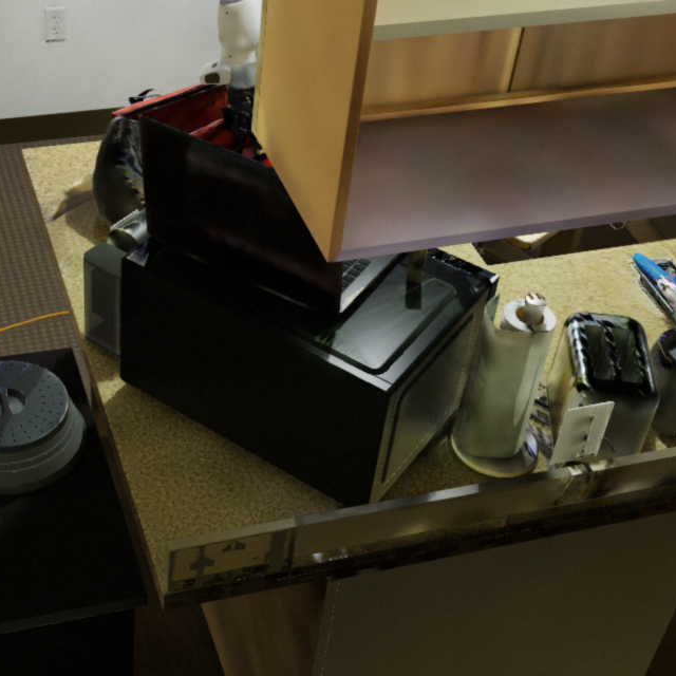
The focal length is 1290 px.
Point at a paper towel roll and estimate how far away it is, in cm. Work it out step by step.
Pixel: (508, 352)
Edge pixels: (469, 369), (538, 387)
Apparent size = sqrt((538 - 469)^2 + (387 - 369)^2) = 71 px
True size: about 11.4 cm
Distance = focal length * true size / apparent size = 1290 * 11.4 / 71 = 207.1 cm
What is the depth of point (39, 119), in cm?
439.1
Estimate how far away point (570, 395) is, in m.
2.149
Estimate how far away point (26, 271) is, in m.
3.896
